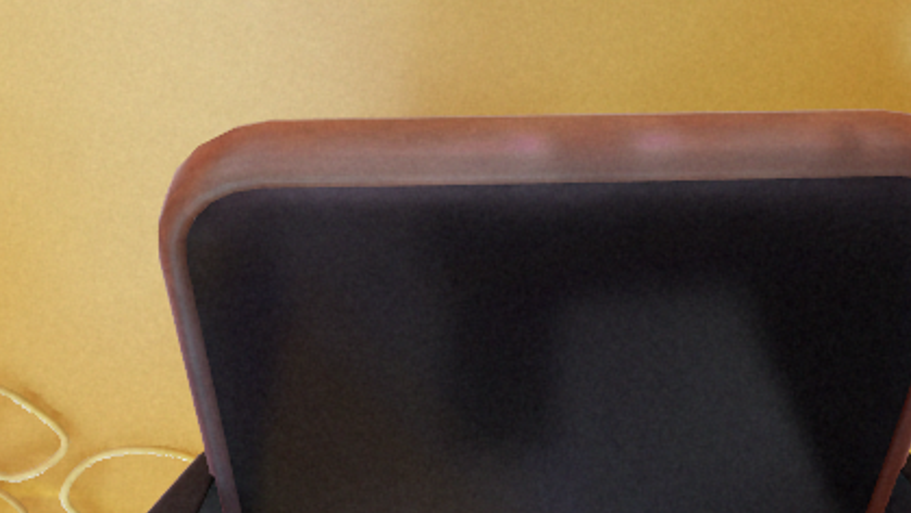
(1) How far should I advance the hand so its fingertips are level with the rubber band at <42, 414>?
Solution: Roughly 6.9 cm.
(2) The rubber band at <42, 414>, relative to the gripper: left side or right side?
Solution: Left.
